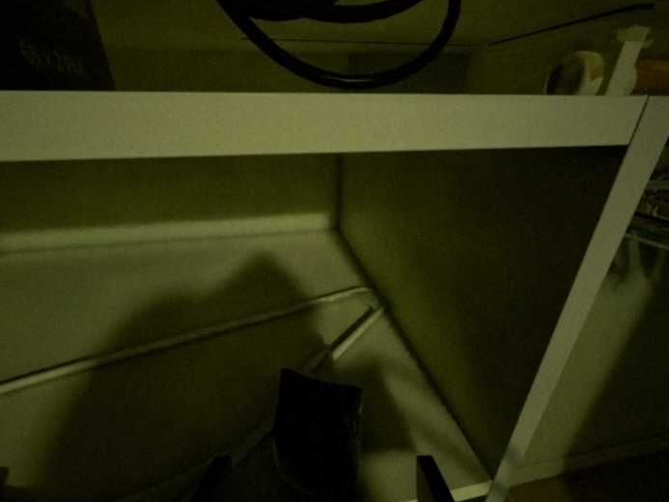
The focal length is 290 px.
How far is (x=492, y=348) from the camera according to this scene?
5.93 inches

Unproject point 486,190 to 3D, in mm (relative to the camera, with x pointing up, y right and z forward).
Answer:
(30, 75, 146)

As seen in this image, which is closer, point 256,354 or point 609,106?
point 609,106

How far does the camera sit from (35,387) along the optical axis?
211 mm

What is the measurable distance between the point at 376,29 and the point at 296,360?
1.038ft

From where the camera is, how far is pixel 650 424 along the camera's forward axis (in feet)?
3.499

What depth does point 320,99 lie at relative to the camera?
6.5 cm

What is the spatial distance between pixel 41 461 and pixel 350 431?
0.178 meters

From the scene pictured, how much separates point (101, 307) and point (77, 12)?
0.268 m

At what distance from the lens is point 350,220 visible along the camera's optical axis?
418 millimetres

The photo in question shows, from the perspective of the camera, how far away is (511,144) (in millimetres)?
79

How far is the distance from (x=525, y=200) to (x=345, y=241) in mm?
333

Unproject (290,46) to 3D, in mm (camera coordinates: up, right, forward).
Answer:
(253, -55, 362)

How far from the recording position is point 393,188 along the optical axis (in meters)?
0.259

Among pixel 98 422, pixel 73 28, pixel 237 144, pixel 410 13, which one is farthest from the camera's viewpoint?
pixel 410 13

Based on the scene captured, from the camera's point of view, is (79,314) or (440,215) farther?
(79,314)

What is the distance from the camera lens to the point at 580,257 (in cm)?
10.3

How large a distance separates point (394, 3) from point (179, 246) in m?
0.417

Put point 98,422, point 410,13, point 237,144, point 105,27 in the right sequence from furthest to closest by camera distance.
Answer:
1. point 105,27
2. point 410,13
3. point 98,422
4. point 237,144

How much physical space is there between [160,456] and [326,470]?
103 mm

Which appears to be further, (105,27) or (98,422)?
(105,27)

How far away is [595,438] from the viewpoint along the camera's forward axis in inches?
40.69

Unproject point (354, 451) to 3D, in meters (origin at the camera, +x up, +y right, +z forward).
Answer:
(-0.105, 0.011, 0.154)
